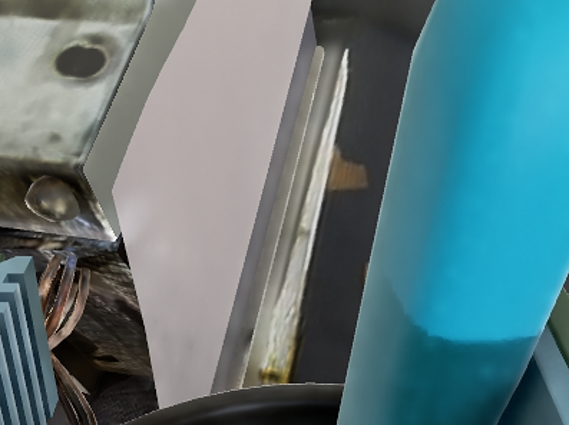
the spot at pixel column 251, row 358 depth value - 35.7 cm
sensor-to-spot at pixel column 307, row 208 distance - 39.4 cm
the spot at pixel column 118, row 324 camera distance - 29.1 cm
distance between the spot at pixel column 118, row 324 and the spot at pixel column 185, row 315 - 3.4 cm
